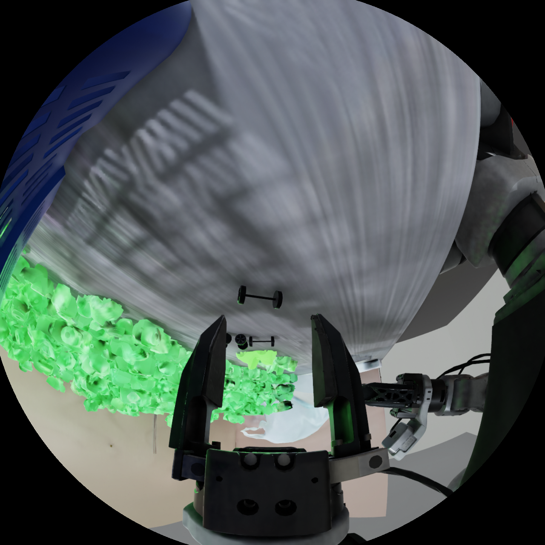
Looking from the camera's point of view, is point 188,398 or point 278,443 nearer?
point 188,398

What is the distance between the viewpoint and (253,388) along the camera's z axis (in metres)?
0.401

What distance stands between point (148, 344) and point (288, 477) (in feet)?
0.666

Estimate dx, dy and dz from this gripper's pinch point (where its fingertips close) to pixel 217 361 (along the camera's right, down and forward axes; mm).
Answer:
(-26, 18, -26)

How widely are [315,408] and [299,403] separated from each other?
2.31 inches

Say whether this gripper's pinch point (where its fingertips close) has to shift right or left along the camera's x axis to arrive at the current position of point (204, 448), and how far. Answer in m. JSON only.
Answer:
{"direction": "left", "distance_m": 0.027}

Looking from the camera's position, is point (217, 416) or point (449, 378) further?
point (217, 416)

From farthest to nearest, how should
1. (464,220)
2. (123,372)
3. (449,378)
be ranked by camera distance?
(123,372)
(449,378)
(464,220)

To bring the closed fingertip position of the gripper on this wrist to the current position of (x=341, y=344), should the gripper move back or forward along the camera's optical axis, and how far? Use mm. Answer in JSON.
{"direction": "back", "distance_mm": 31}

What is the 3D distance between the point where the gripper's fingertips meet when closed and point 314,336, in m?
0.028

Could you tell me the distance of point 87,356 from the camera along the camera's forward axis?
5.94 inches

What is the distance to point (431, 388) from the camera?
155 millimetres

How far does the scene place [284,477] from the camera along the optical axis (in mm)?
32

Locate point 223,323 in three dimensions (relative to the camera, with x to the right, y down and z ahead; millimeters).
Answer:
(-28, 29, 107)

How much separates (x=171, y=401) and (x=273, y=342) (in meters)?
0.241

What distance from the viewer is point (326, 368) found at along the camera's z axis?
0.074 m

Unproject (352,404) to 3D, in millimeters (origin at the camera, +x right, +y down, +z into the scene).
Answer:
(32, 52, 61)

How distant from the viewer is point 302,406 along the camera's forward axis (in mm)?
535

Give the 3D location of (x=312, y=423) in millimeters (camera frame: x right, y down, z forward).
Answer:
(126, 473, 480)

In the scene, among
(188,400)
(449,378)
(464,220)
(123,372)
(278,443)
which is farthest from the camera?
(278,443)

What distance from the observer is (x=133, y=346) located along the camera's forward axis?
0.185 meters

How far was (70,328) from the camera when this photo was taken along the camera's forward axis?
13.5 cm

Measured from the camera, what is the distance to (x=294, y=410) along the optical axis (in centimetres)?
53.4

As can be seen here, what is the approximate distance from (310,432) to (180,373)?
0.492 m

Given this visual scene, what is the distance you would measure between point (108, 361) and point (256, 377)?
304 mm

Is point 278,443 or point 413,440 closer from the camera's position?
point 413,440
